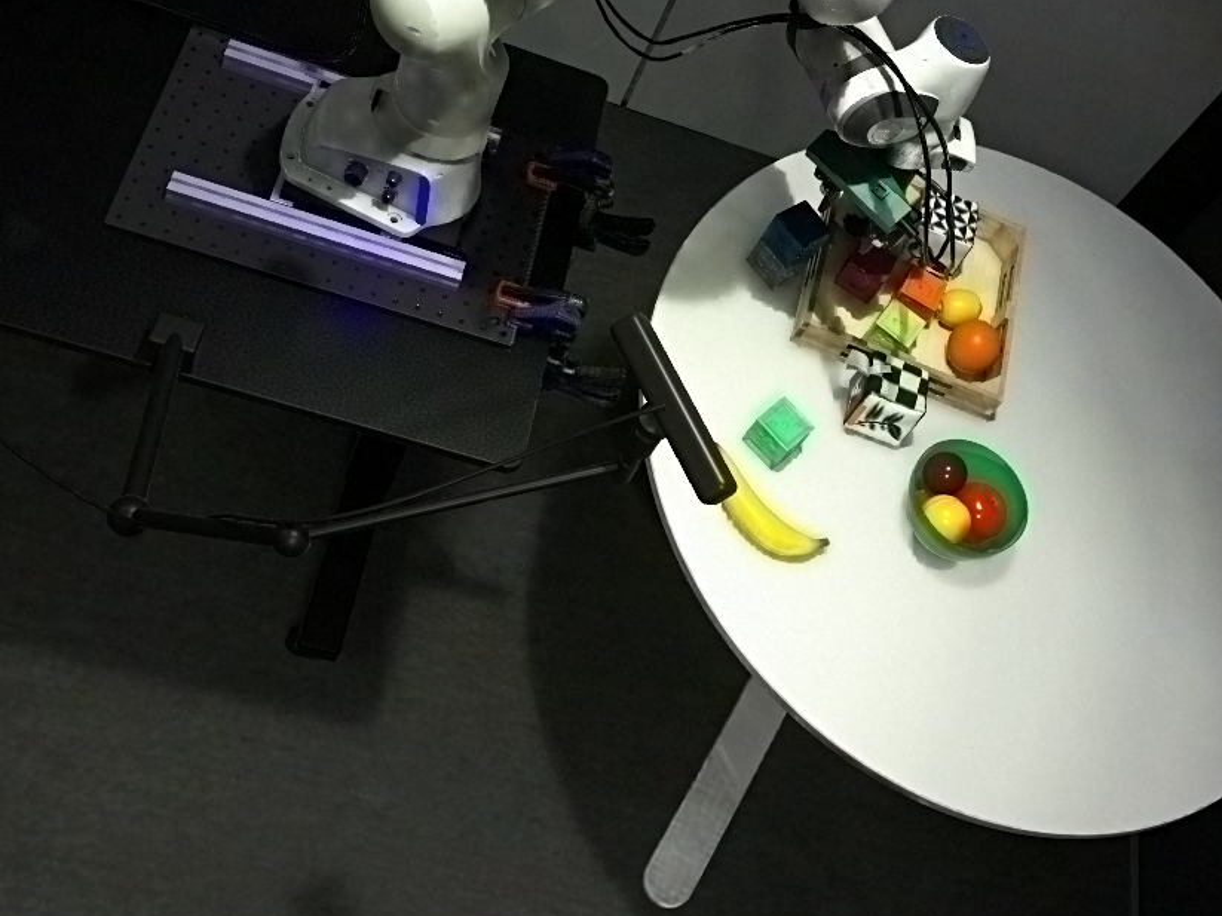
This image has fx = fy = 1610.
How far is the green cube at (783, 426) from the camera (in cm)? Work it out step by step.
Real size: about 7.5 cm
Endpoints: (755, 454), (799, 411)
Size in pixels = sqrt((799 - 755)^2 + (454 - 411)^2) = 62 px
Distance from the camera = focal length * real size / size in pixels = 1610 * 7.5 / 62 = 194.8 cm
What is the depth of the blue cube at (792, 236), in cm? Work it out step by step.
Real size: about 7.4 cm
Endpoints: (773, 252), (819, 215)
Size in pixels = sqrt((819 - 773)^2 + (252 - 215)^2) = 59 px
Distance from the camera = focal length * real size / size in pixels = 1610 * 7.4 / 59 = 201.9 cm
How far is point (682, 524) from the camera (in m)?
1.860
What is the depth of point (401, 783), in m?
2.330
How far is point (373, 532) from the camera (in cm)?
239.7
